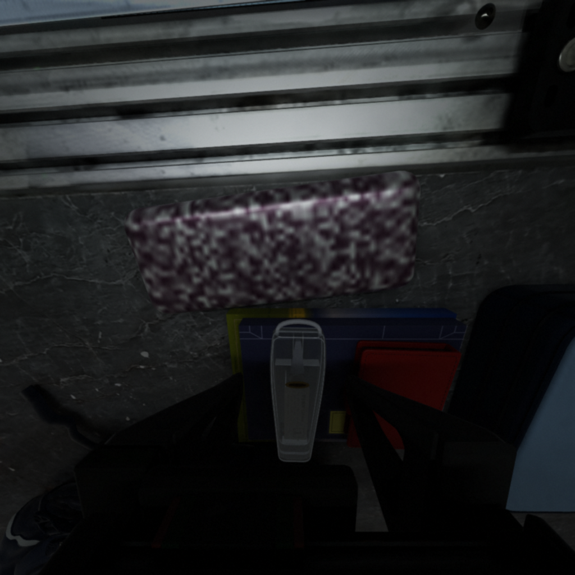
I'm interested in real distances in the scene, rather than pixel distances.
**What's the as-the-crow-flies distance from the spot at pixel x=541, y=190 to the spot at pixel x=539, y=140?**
3.6 centimetres

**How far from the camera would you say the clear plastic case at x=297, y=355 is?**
13.8 centimetres

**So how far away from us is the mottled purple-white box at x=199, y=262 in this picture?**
12.7 centimetres

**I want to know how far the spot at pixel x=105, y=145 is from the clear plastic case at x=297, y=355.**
21.0 centimetres

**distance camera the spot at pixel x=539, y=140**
14.1 centimetres

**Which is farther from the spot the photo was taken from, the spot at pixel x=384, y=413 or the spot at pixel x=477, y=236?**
the spot at pixel x=477, y=236

